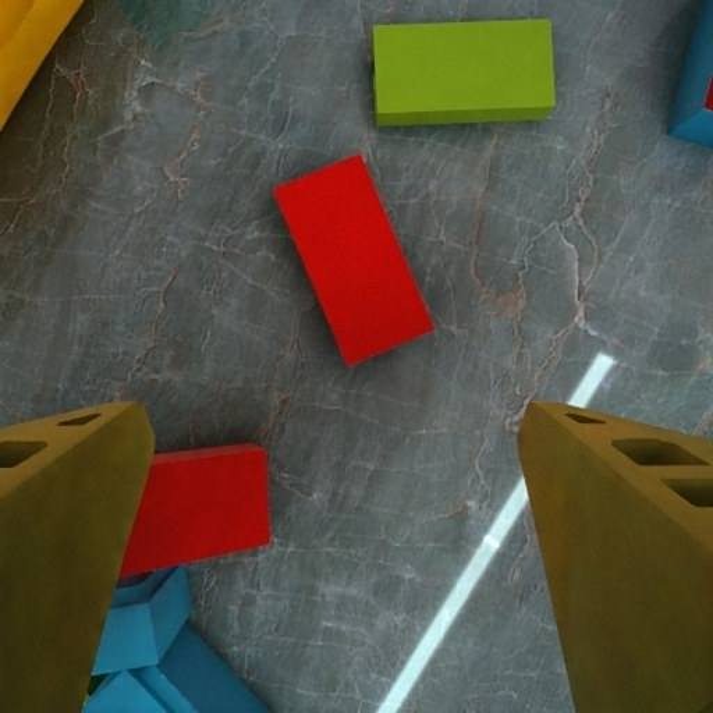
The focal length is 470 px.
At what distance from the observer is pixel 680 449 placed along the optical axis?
74 millimetres

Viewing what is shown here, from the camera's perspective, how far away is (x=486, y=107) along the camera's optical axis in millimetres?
166

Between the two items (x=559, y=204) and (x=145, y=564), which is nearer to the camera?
(x=145, y=564)

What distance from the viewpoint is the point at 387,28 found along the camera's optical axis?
16.6 centimetres

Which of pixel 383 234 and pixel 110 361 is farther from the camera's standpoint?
pixel 110 361

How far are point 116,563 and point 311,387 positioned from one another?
0.097 metres

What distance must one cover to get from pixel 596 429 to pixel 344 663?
148 mm

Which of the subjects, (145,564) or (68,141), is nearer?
(145,564)

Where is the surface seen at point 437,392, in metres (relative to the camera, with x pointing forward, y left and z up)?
(0.179, -0.031, -0.014)

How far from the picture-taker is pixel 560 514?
0.084 m

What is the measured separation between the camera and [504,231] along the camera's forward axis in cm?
18.0

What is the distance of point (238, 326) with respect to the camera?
17.8 cm

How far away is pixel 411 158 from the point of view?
18.0cm

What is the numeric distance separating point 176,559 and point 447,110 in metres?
0.175

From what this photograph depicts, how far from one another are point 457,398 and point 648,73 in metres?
0.147

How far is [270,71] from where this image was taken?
0.589 ft

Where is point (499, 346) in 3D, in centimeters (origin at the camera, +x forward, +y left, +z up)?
(17.9, -5.5, 0.4)
